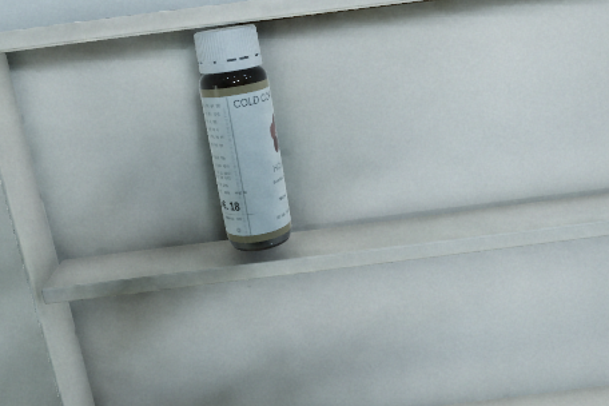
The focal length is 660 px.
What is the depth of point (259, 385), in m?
0.280
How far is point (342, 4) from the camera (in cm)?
21.3
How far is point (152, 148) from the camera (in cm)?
25.1
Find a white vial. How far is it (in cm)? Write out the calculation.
Pixel: (242, 186)
Endpoints: (231, 70), (260, 250)
Size in the image = √((260 - 231)² + (250 - 70)²) = 182 px
Real size ≈ 6.4 cm
Depth = focal length · real size / size in the image = 660 · 6.4 / 182 = 23.2 cm
